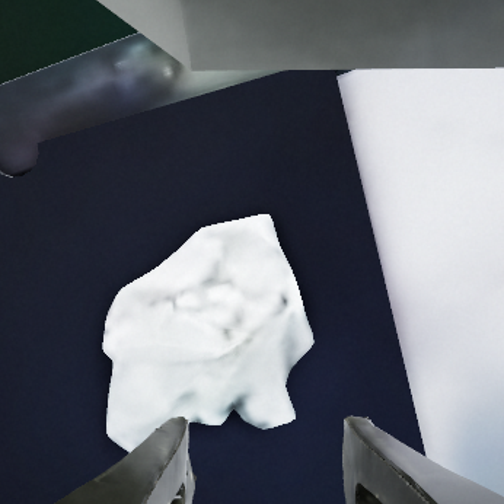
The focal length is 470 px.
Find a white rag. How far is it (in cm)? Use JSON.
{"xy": [214, 318], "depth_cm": 27.8}
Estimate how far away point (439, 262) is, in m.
0.287
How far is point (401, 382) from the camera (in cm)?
29.3
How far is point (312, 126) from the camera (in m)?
0.269
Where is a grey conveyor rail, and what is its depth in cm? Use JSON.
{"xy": [21, 101], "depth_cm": 27.2}
